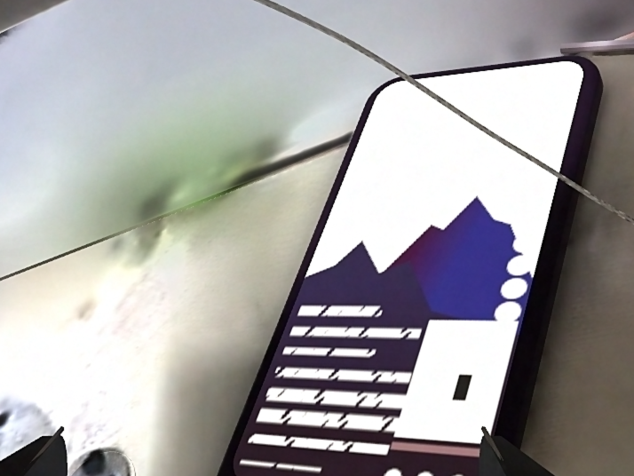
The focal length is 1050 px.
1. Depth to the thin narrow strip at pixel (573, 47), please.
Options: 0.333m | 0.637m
0.333m
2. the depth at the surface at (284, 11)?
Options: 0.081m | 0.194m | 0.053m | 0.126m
0.194m
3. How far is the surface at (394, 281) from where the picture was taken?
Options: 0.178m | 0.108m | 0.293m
0.293m
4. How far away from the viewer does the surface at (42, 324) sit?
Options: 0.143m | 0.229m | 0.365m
0.365m
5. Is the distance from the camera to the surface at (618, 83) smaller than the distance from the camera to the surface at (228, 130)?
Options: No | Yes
Yes
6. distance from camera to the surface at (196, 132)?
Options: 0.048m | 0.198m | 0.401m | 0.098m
0.401m
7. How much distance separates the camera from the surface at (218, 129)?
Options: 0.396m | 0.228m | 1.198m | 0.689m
0.396m
